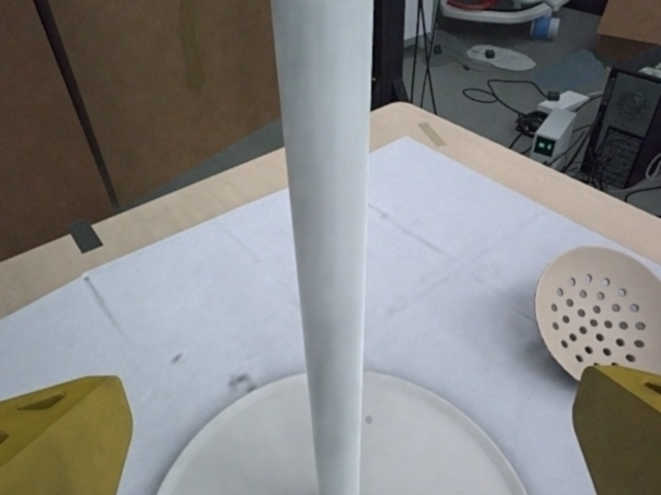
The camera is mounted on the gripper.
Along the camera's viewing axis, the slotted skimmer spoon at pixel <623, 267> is 37.7 cm out.
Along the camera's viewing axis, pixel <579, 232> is 47.4 cm out.
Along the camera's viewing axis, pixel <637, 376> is 8.2 cm out.
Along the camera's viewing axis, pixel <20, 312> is 41.5 cm out.
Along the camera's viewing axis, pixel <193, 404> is 34.7 cm out.
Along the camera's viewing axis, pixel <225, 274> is 44.3 cm out.
